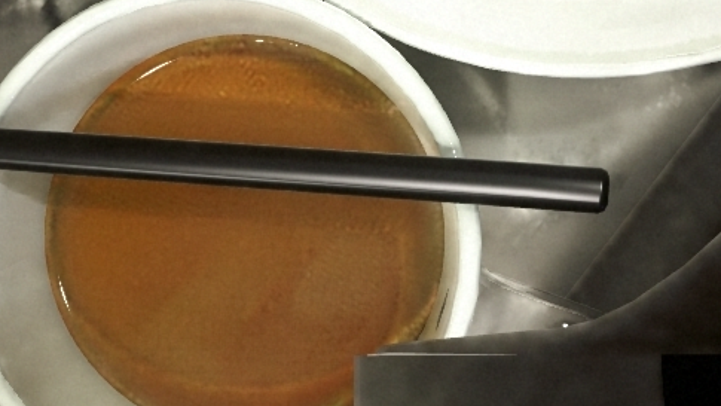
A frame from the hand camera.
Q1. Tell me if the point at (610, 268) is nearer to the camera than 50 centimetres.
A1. yes

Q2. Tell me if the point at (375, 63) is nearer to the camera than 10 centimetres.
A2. no

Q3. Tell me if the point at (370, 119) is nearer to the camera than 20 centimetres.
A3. no

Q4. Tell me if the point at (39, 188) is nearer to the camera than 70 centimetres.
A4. yes

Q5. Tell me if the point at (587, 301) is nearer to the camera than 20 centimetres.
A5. no

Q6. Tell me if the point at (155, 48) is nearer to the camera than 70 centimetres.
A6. yes

